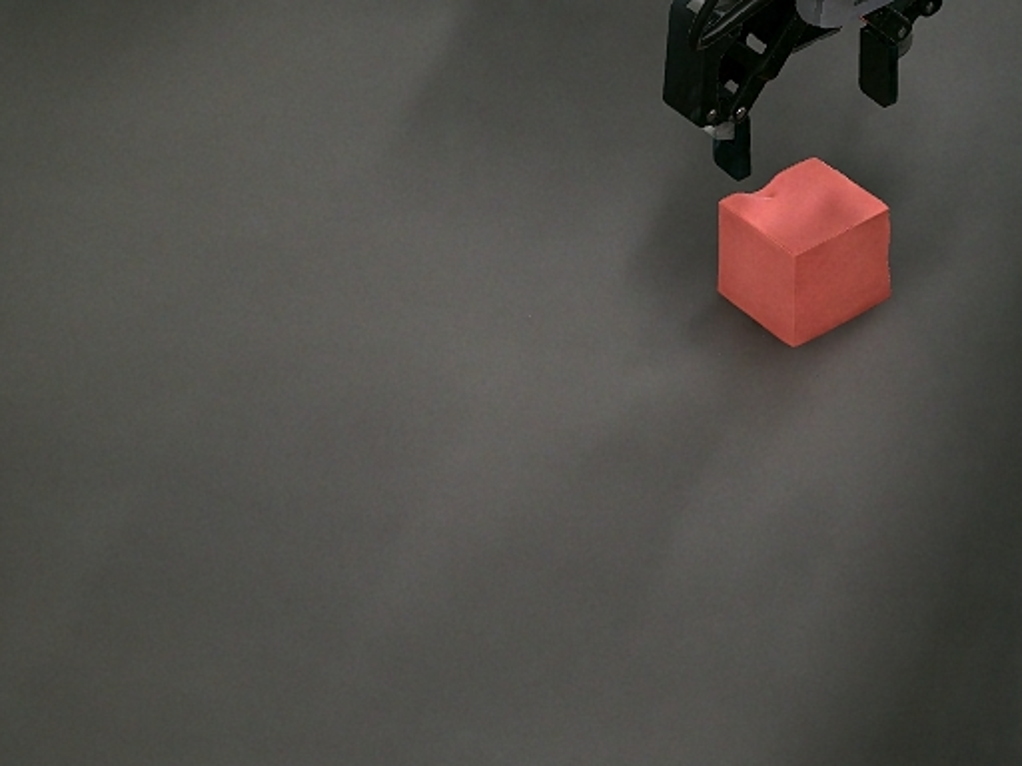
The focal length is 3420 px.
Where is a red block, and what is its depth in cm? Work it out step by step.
Position in the image: (807, 252)
Opposite edges: (719, 293), (887, 209)
Size in the image = sqrt((887 - 719)**2 + (293 - 209)**2) = 188 px
True size ~ 9.9 cm
Depth = focal length * true size / size in the image = 3420 * 9.9 / 188 = 180.1 cm
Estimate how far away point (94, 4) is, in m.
1.970
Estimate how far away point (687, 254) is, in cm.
175.8
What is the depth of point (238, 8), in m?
1.957
